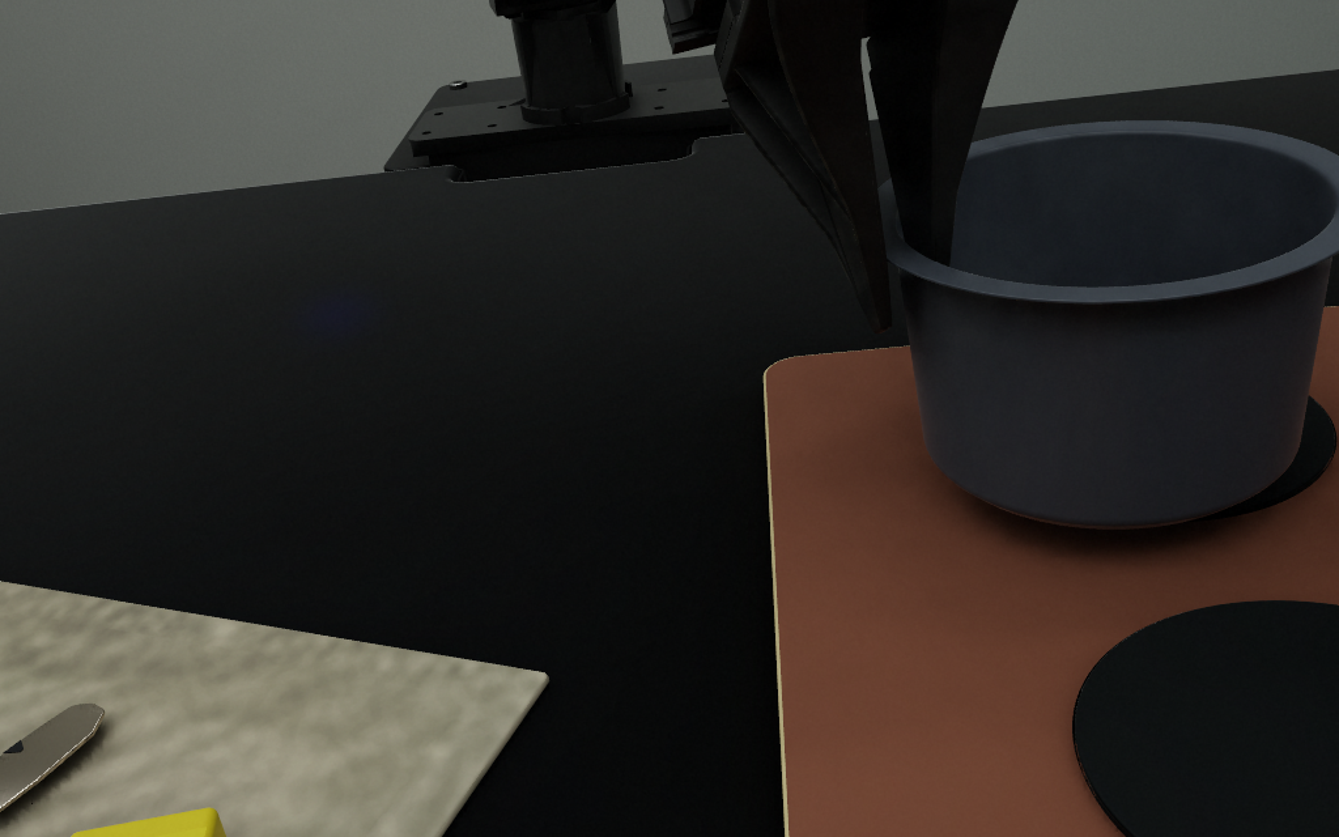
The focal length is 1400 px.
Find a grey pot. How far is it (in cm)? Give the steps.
Position in the image: (1070, 381)
Edges: (906, 324), (1320, 324)
Apparent span = 1320 − 906 = 414 px
True span ≈ 10.2 cm
Depth = focal length × true span / apparent span = 1400 × 10.2 / 414 = 34.5 cm
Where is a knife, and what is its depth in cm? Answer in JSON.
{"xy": [43, 746], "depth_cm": 36.3}
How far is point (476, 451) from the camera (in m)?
0.496
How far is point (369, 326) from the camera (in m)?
0.611
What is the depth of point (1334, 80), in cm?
75.0
